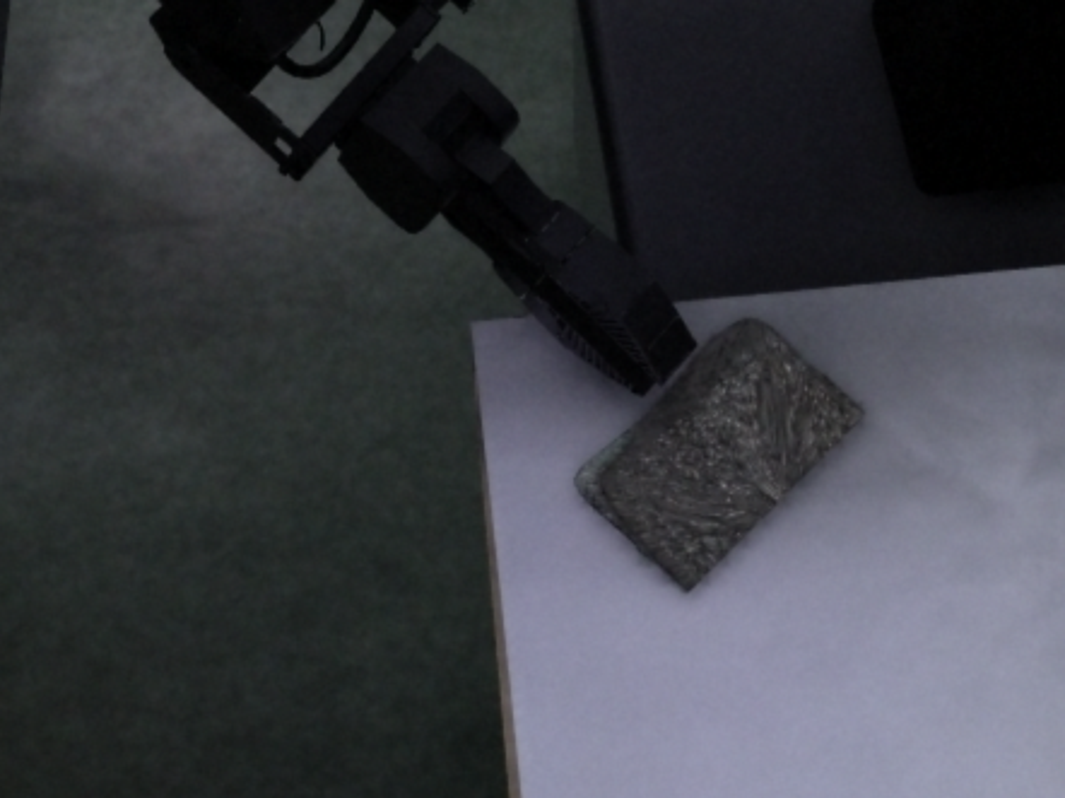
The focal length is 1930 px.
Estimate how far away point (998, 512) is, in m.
0.92
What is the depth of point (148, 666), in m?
1.57
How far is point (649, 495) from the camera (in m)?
0.92
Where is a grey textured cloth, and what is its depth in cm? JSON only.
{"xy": [716, 473], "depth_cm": 92.1}
